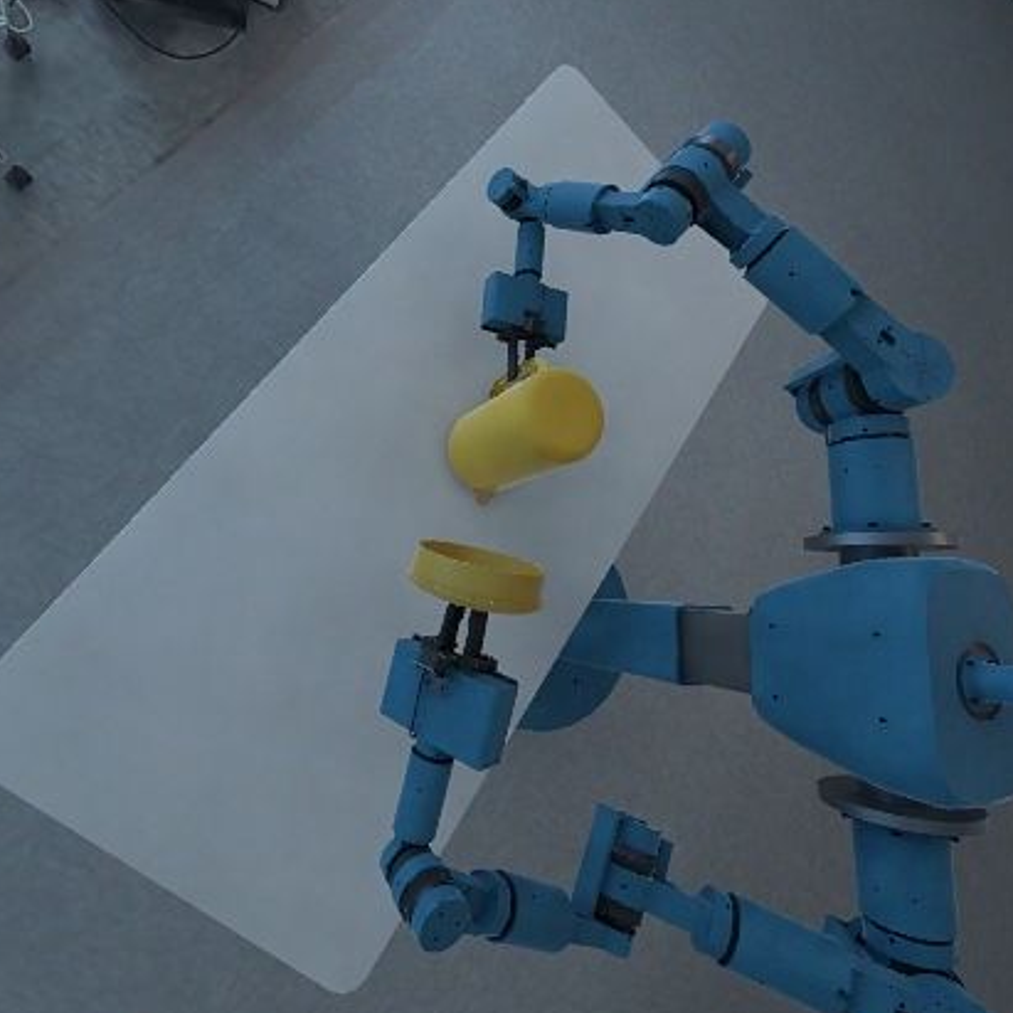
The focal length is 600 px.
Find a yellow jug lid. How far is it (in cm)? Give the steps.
Pixel: (504, 577)
Edges: (411, 562), (542, 595)
Size in the image = sqrt((542 - 411)^2 + (595 - 562)^2) = 135 px
Physical size: about 13.6 cm
Depth = focal length * physical size / size in the image = 600 * 13.6 / 135 = 60.4 cm
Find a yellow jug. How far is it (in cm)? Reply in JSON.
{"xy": [563, 435], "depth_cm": 82.3}
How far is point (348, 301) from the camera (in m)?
1.03
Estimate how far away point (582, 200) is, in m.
0.86
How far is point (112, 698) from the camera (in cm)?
83.1
